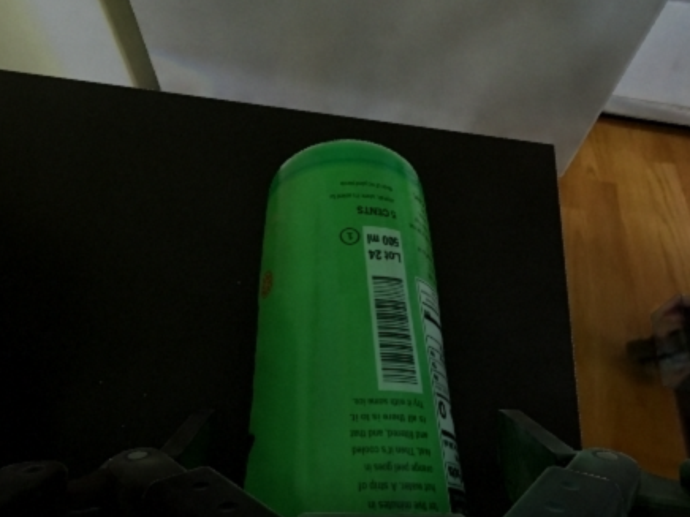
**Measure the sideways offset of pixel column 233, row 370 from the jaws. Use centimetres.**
left by 4.8

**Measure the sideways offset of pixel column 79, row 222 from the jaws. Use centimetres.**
left by 13.5

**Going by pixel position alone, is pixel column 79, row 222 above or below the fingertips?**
above

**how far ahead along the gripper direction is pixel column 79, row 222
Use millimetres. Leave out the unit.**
80

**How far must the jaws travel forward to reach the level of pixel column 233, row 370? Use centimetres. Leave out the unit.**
3.9

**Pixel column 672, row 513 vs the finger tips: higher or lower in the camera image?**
lower

